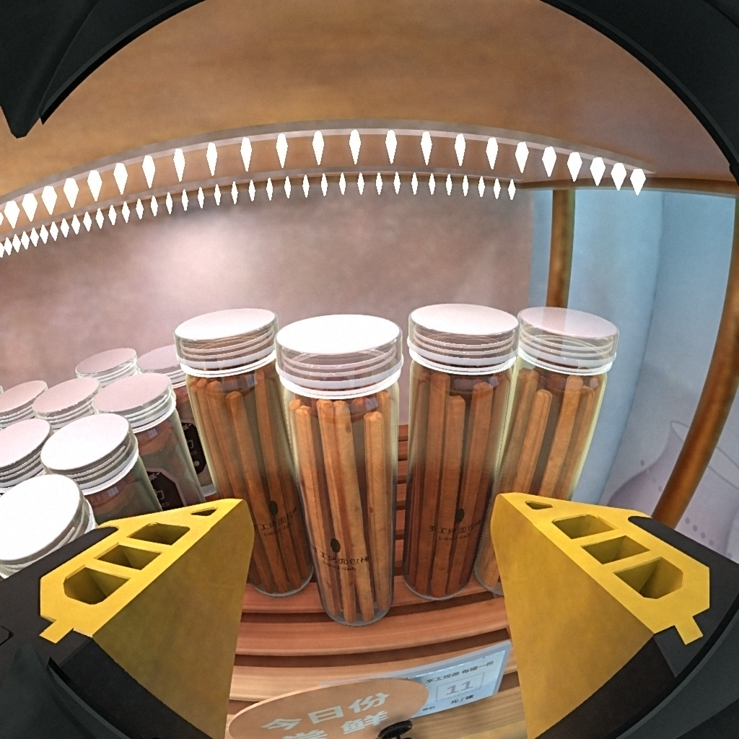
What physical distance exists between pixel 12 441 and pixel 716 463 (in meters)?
0.756

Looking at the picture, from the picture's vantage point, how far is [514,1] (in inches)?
1.57

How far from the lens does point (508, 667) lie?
0.181m

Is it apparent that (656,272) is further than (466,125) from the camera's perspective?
Yes

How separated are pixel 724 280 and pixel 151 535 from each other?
0.602m

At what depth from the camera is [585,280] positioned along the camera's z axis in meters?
0.468

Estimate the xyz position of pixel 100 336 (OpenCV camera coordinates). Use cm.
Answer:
(-35.1, -4.3, 40.8)

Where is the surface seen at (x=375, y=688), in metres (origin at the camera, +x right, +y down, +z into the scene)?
(0.002, 0.124, 0.111)

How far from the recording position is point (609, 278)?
0.471m

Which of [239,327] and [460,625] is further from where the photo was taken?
[460,625]

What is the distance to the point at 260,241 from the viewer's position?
39.1cm

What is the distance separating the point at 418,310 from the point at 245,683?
254 millimetres

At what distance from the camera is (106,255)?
0.370 m

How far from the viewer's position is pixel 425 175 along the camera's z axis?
0.357 m

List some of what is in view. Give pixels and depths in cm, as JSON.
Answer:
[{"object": "clear breadstick container", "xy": [345, 463], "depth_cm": 15.8}]

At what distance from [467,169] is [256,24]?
0.283 meters

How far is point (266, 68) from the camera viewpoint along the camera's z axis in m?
0.073

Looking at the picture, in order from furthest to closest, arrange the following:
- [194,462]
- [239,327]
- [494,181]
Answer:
[494,181] → [194,462] → [239,327]
